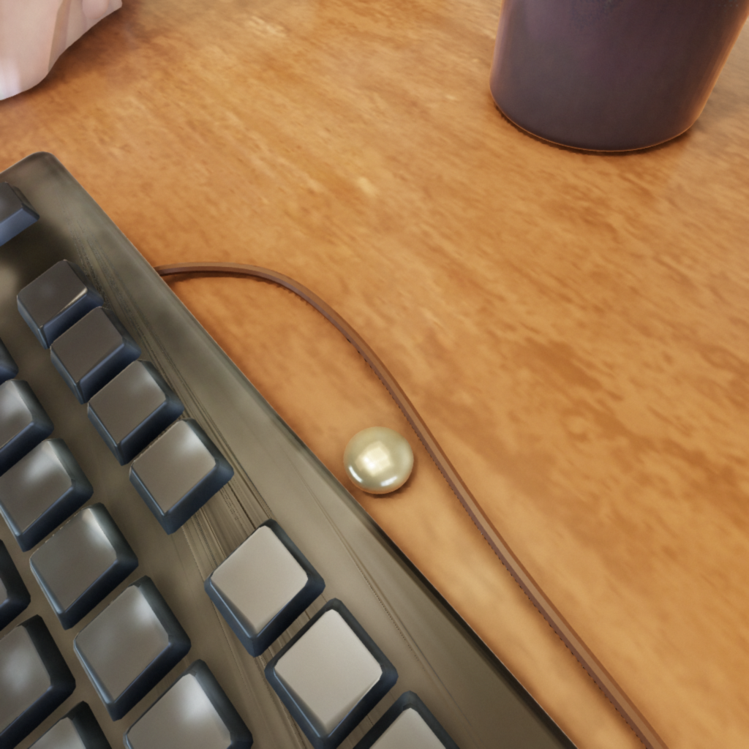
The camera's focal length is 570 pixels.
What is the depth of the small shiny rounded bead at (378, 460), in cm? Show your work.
Real size ≈ 1.7 cm
Edge pixels: (343, 460), (413, 460)
Apparent size = 413 - 343 = 70 px
Distance = focal length * real size / apparent size = 570 * 1.7 / 70 = 13.8 cm
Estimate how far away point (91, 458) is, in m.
0.119
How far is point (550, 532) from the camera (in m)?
0.133
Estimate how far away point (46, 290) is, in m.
0.134
